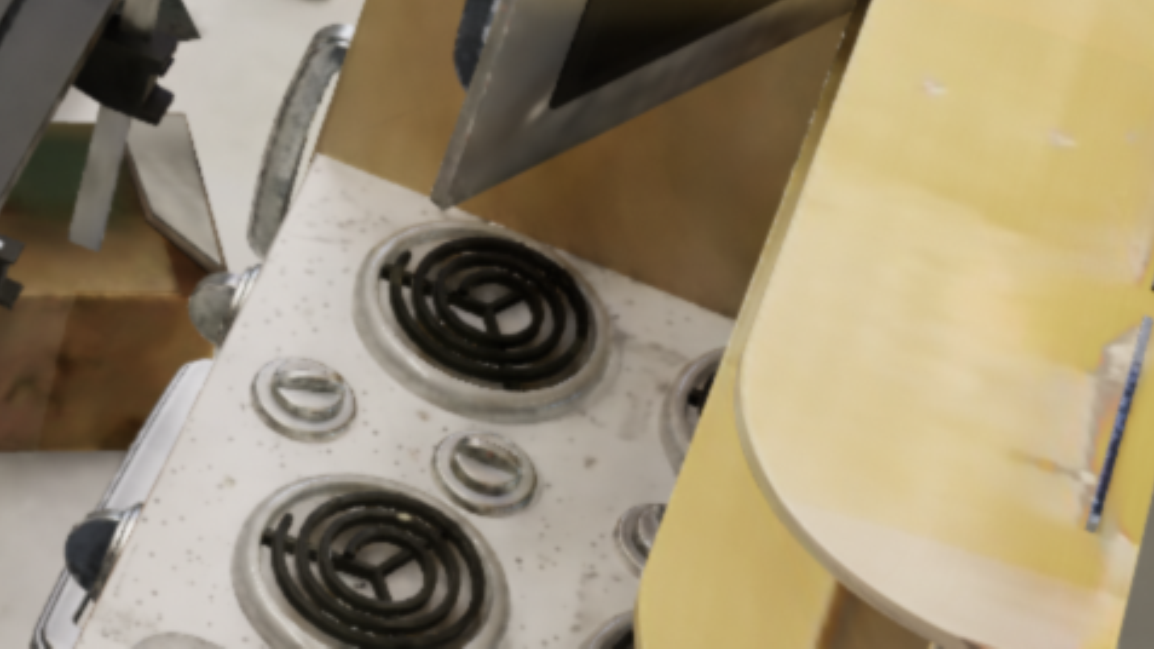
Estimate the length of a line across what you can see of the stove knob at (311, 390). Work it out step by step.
Actual size ≈ 3.7 cm
Edges: (274, 372), (342, 406)
Apparent size = √((342 − 274)² + (406 − 372)²) = 76 px
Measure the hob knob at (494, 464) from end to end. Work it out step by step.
Actual size ≈ 3.6 cm
Edges: (450, 464), (524, 464)
Apparent size = 524 − 450 = 74 px
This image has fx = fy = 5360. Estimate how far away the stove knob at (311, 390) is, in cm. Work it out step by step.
Depth = focal length × actual size ÷ apparent size = 5360 × 3.7 ÷ 76 = 260.9 cm
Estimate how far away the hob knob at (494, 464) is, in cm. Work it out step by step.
Depth = focal length × actual size ÷ apparent size = 5360 × 3.6 ÷ 74 = 260.8 cm
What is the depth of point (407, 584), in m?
2.535
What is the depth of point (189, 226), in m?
3.317
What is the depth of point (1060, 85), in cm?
225.7
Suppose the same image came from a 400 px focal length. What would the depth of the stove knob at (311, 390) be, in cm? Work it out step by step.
Depth = focal length × actual size ÷ apparent size = 400 × 3.7 ÷ 76 = 19.5 cm
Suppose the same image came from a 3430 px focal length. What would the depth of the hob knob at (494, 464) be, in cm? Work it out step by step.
Depth = focal length × actual size ÷ apparent size = 3430 × 3.6 ÷ 74 = 166.9 cm
